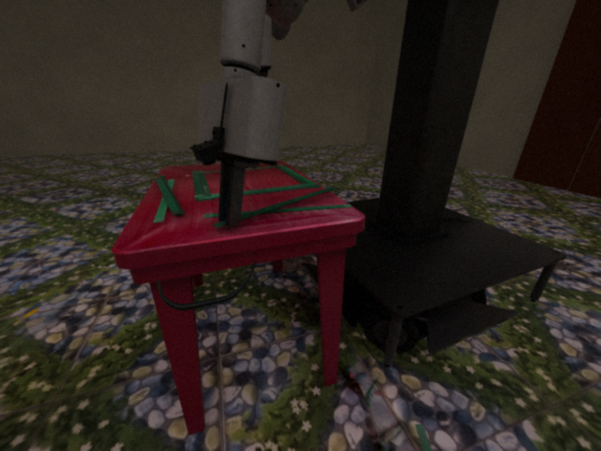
depth excess of the spot at pixel (440, 127) over the spot at pixel (246, 123):
31.3 centimeters
the green strip at (250, 214) depth:
41.3 centimeters
the spot at pixel (386, 270) depth value:
59.8 centimeters
the spot at pixel (488, 30) depth from viewpoint:
55.6 centimeters
the green strip at (250, 214) → the spot at pixel (488, 30) length:
65.4 centimeters
how much farther the spot at pixel (433, 226) is than the spot at pixel (262, 7):
43.8 centimeters
